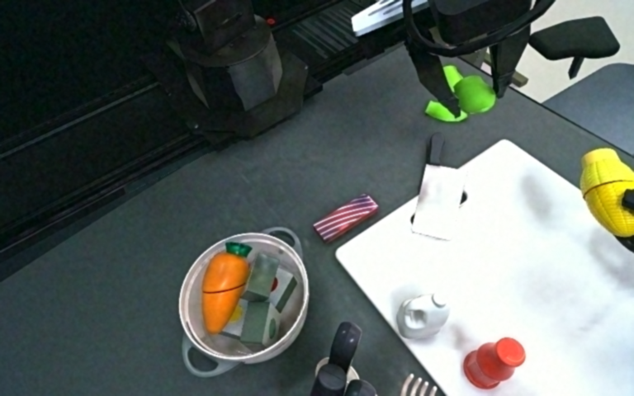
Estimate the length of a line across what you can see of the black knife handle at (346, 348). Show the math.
Physical span ≈ 1.4 cm
Edge pixels: (332, 343), (355, 351)
Span in pixels = √((355 - 332)² + (351 - 343)²) = 24 px
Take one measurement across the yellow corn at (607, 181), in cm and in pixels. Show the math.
Physical span ≈ 7.3 cm
Edge pixels: (607, 148), (607, 230)
Span in pixels = 230 - 148 = 82 px
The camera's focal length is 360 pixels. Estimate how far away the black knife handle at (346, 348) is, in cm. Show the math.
Depth = focal length · physical span / span in pixels = 360 · 1.4 / 24 = 21.0 cm
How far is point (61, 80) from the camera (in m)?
0.564
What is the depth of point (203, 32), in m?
0.433
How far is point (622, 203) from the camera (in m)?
0.283
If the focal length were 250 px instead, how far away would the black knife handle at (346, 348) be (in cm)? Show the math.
Depth = focal length · physical span / span in pixels = 250 · 1.4 / 24 = 14.6 cm
